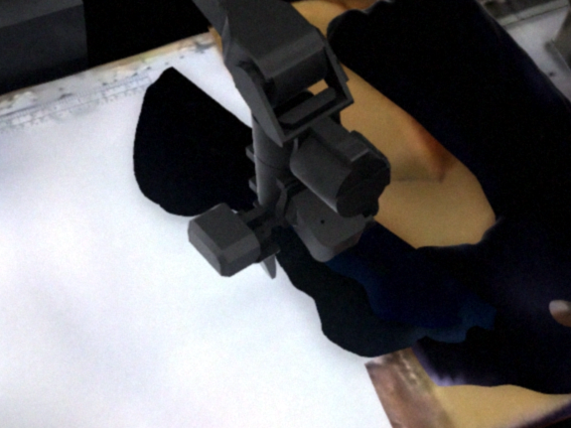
The z-distance from the camera to the surface at column 367, row 236 is 1.66 m.
The surface at column 388, row 252 is at a depth of 1.65 m.
The distance from the camera to the surface at column 170, row 69 is 1.79 m.
The depth at the surface at column 365, row 47 is 1.78 m.
The distance separating the surface at column 170, row 69 and the surface at column 501, row 224 is roughly 0.38 m.
